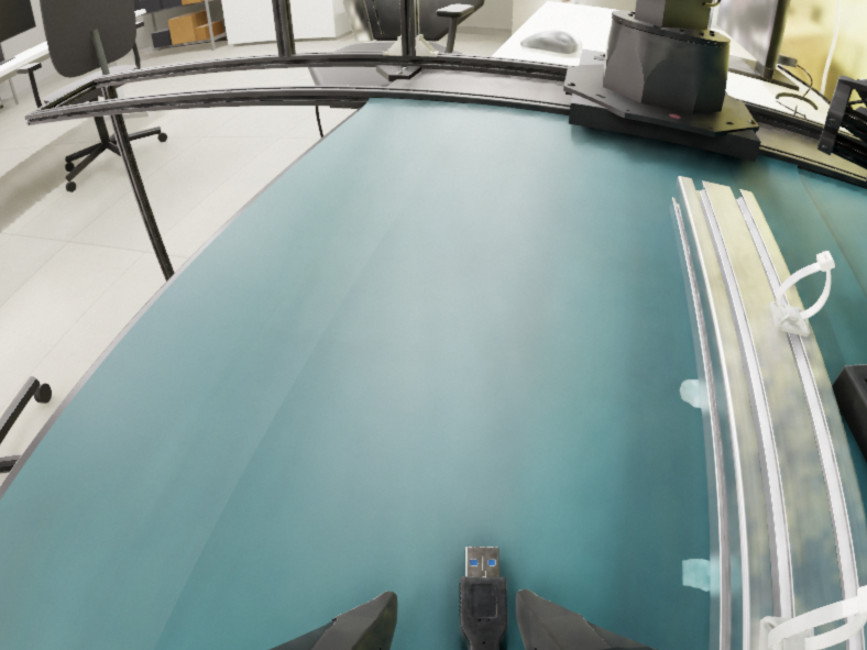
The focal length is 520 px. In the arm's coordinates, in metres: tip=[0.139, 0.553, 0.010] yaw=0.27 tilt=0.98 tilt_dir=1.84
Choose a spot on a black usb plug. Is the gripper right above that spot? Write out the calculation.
Black usb plug: pixel (473, 598)
Going straight down, the gripper lands at: (455, 627)
Offset right in the image ≈ 0.005 m
Offset up in the image ≈ 0.008 m
Image right, in the arm's axes = (cos(yaw), sin(yaw)) = (cos(0.27), sin(0.27)) = (0.964, 0.267)
Image up, in the arm's axes = (-sin(yaw), cos(yaw)) = (-0.267, 0.964)
Move = offset right * image right + offset up * image up = 0.005 * (0.964, 0.267) + 0.008 * (-0.267, 0.964) = (0.003, 0.009) m
Target = tip + move = (0.139, 0.553) + (0.003, 0.009) = (0.142, 0.562) m
Distance to move = sqrt(0.003^2 + 0.009^2) = 0.009 m
Lined up (within 0.02 m)? 0.009 < 0.02, so yes
